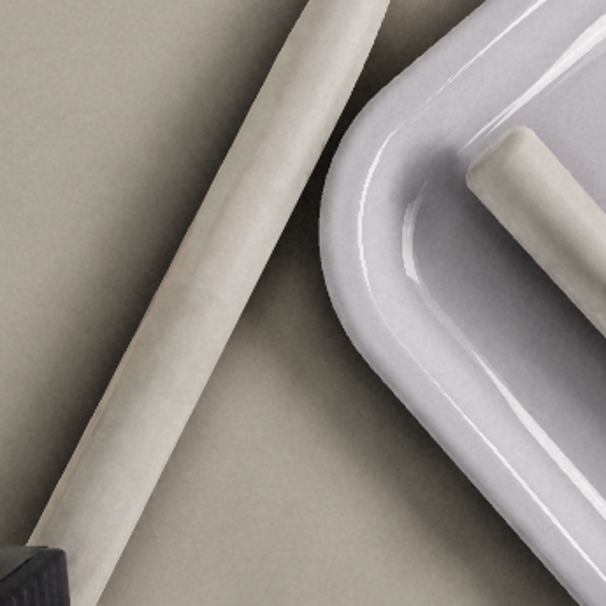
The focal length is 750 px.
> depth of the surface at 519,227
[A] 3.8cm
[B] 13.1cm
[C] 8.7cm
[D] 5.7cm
B
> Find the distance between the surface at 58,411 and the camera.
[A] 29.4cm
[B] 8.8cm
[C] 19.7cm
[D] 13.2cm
D
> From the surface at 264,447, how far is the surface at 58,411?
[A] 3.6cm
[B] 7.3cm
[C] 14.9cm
A
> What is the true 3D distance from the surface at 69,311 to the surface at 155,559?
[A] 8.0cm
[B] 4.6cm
B
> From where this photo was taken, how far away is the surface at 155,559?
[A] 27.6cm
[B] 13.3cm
B
